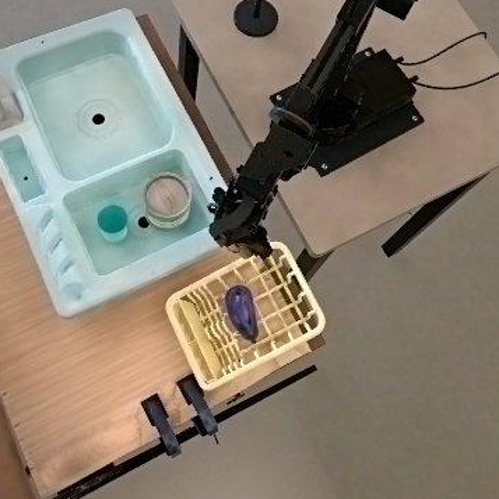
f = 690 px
Query: What would you say the width of the yellow dish rack at (182, 323) is?
Options: 7.1 in | 4.9 in
Result: 7.1 in
Query: If I drew a straight line from the purple eggplant at (238, 305) to the blue clamp at (187, 385), how long would it be?
Options: 2.6 in | 4.7 in
Result: 4.7 in
Query: What's the range from the camera to the blue clamp at (187, 385)?
Options: 35.1 in | 21.4 in
Result: 35.1 in
